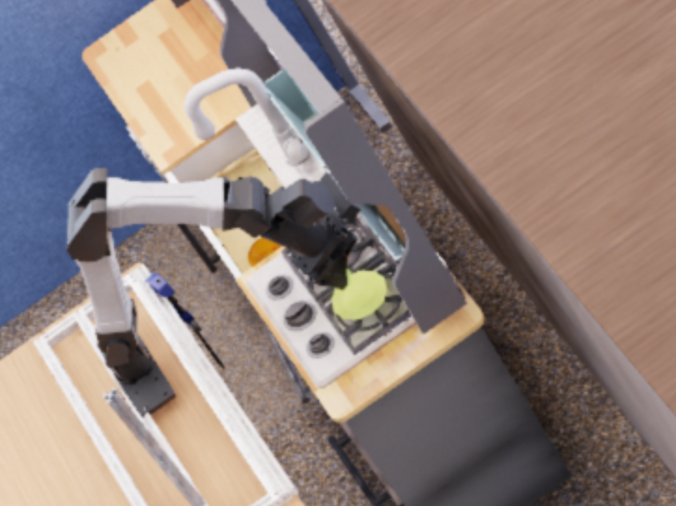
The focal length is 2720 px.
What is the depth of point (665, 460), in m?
4.579
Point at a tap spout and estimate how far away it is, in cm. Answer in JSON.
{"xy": [198, 118], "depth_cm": 456.4}
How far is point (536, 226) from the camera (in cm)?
416.6
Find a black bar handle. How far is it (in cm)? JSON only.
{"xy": [337, 445], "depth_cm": 478.5}
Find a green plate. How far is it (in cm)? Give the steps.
Location: (359, 294)
Opposite edges: (338, 315), (381, 276)
Apparent size = √((381 − 338)² + (315 − 276)²) = 58 px
True size ≈ 9.5 cm
Distance from the camera = focal length × true size / apparent size = 2720 × 9.5 / 58 = 445.5 cm
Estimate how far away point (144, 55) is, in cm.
500.2
